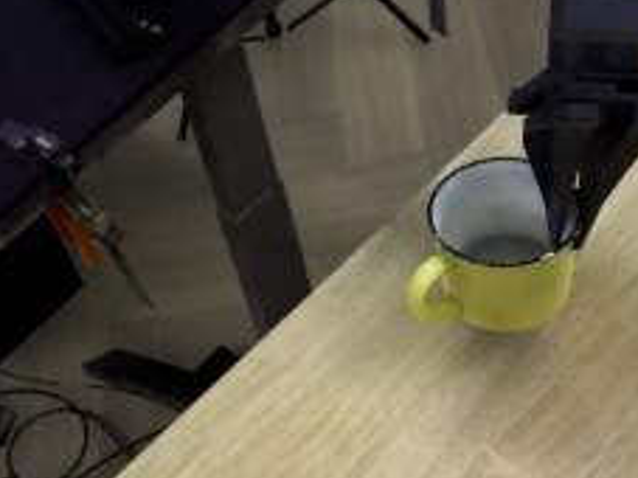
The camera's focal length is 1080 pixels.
**What is the distance between the camera and the yellow cup at (493, 203)?**
79.6 centimetres

**What is the distance between the camera and pixel (526, 215)?**
79.9 centimetres

**What is the distance between the camera and pixel (49, 82)?**
98.3 centimetres

**What is the distance between the camera and pixel (35, 330)?**
180.9 centimetres

**What is the distance between the camera and pixel (265, 240)?**
132.9 centimetres

**What is the distance between the camera and pixel (35, 395)?**
173.1 centimetres

